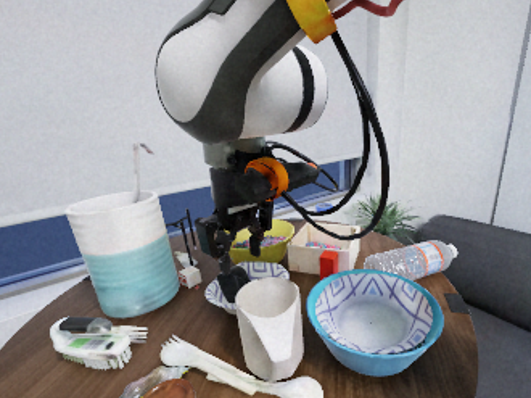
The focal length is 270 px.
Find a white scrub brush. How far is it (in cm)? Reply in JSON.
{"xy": [100, 345], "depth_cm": 37.2}
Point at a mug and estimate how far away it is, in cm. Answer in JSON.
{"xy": [259, 306], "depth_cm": 38.1}
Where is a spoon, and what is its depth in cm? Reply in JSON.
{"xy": [176, 352], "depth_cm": 37.7}
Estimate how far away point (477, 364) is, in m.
0.344
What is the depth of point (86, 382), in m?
0.350
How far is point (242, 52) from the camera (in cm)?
18.4
